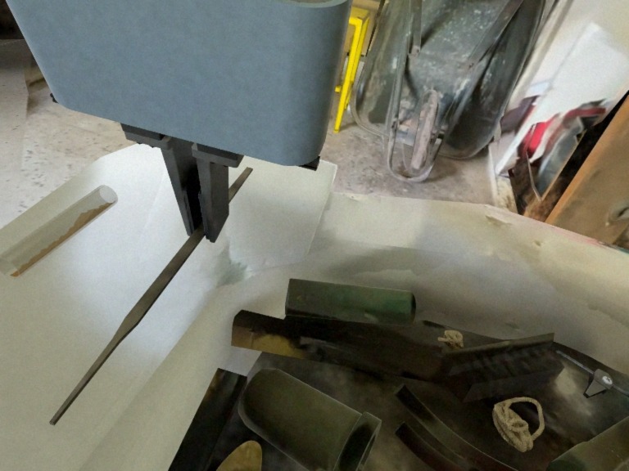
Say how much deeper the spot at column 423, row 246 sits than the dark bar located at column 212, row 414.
Around 11.8 centimeters.
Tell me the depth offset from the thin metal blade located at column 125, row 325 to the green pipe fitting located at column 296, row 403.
Around 5.5 centimeters.
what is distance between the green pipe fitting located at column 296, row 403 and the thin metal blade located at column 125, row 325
Around 12.5 centimeters.
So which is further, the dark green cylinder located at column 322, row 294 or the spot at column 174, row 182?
The dark green cylinder located at column 322, row 294.
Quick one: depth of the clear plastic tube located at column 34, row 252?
Around 27.5 centimeters.
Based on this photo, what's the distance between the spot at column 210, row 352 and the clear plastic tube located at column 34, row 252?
Around 14.1 centimeters.
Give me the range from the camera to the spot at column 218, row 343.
Around 32.8 centimeters.
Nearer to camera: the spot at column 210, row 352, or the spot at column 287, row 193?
The spot at column 210, row 352.
